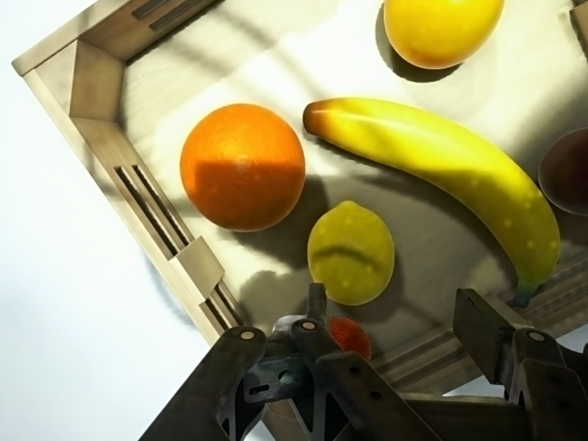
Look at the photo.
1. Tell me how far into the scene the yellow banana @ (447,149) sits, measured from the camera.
19.5 centimeters.
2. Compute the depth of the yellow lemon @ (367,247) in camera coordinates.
Roughly 19.4 centimeters from the viewpoint.
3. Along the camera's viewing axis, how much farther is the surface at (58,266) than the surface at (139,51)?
Around 3.8 centimeters deeper.
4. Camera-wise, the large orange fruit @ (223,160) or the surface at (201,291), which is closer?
the large orange fruit @ (223,160)
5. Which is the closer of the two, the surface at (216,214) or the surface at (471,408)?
The surface at (471,408) is nearer.
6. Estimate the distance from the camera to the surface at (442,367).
It's 23.0 centimeters away.
